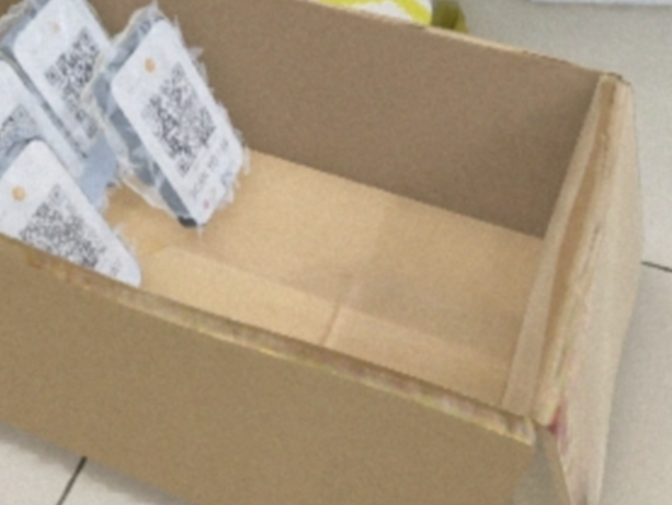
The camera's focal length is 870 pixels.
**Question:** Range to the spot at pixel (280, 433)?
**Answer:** approx. 0.494 metres

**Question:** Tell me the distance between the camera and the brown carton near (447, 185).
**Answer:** approx. 0.738 metres

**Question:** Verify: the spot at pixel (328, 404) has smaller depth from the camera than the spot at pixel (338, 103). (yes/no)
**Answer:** yes

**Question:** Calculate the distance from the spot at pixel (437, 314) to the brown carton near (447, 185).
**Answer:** approx. 0.116 metres

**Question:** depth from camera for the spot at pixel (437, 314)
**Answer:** approx. 0.687 metres

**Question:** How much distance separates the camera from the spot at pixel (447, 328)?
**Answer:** approx. 0.679 metres

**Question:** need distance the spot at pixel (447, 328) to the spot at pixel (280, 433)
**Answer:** approx. 0.224 metres

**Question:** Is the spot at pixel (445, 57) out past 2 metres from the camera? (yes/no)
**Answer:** no

